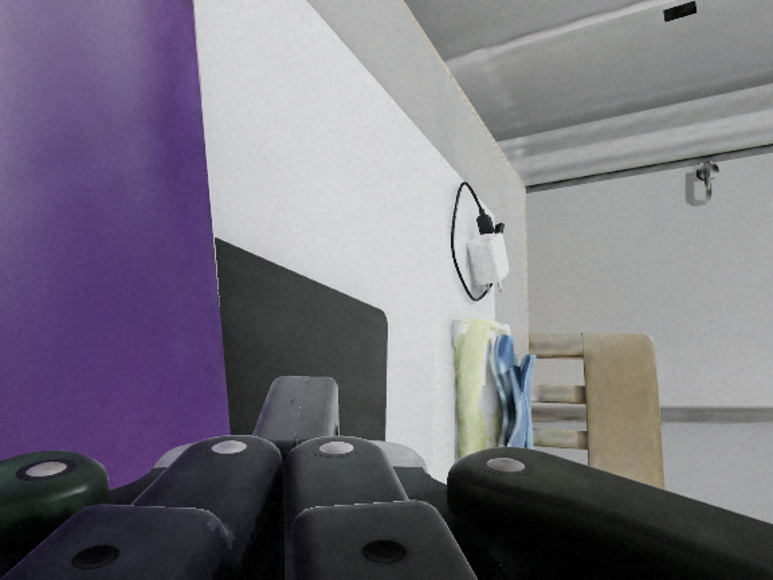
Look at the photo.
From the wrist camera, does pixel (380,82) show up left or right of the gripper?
right
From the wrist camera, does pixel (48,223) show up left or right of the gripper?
left
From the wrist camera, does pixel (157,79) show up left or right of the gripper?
left
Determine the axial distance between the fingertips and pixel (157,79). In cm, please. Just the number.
14.2
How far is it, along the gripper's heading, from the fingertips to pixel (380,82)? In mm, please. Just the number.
415
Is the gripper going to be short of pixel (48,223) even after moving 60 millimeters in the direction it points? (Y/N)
Y
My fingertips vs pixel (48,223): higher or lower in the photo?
lower
